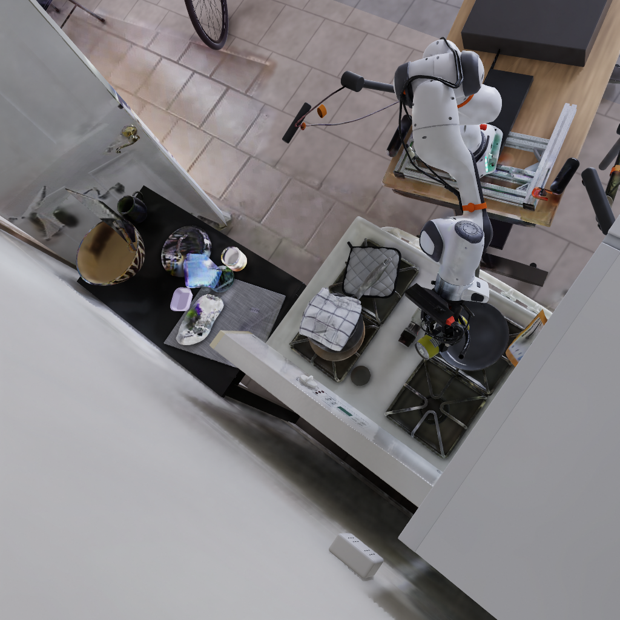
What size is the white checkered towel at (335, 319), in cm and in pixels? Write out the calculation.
Real size ≈ 15.1 cm
Edges: (307, 306), (353, 328)
Apparent size = √((353 − 307)² + (328 − 306)²) = 51 px
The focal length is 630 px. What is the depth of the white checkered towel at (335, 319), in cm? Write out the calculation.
Distance from the camera = focal length × real size ÷ apparent size = 630 × 15.1 ÷ 51 = 186.5 cm
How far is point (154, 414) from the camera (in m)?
1.388
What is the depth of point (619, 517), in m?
1.042
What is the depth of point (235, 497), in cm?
118.4
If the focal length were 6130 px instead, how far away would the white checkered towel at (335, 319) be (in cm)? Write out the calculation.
Distance from the camera = focal length × real size ÷ apparent size = 6130 × 15.1 ÷ 51 = 1815.0 cm
